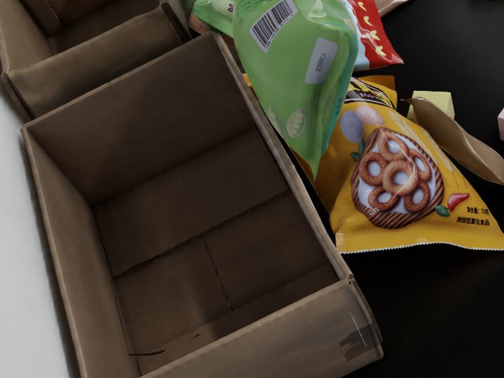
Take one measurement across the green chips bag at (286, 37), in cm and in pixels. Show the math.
Actual span ≈ 8.7 cm
Edges: (240, 60), (347, 9)
Span in the image = sqrt((347 - 240)^2 + (60 - 9)^2) = 119 px
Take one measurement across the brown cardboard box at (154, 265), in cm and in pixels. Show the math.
Actual span ≈ 21.2 cm
Edges: (65, 311), (306, 189)
Span in the image = sqrt((306 - 65)^2 + (311 - 189)^2) = 270 px
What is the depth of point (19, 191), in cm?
73.3
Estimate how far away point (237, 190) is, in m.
0.84
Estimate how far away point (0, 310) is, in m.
0.57
